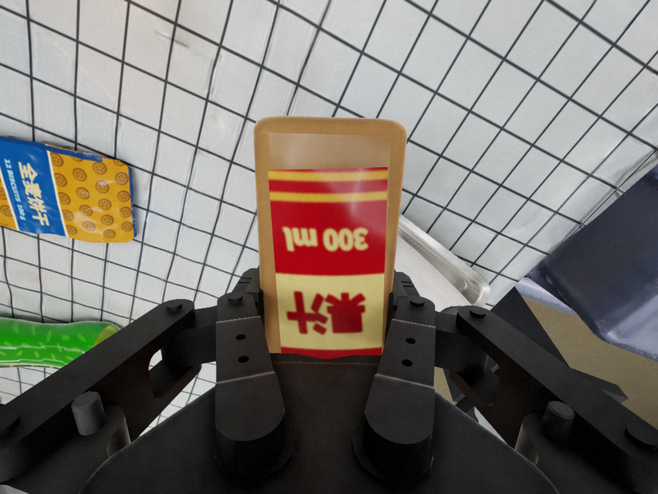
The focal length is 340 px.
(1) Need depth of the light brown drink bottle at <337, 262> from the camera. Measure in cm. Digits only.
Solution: 11.5
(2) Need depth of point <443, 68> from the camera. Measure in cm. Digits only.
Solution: 29.7
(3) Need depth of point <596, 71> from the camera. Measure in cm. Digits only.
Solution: 29.7
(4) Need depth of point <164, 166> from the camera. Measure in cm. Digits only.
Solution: 34.9
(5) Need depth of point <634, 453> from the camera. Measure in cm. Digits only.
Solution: 6.2
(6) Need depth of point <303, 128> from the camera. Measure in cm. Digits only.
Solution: 10.2
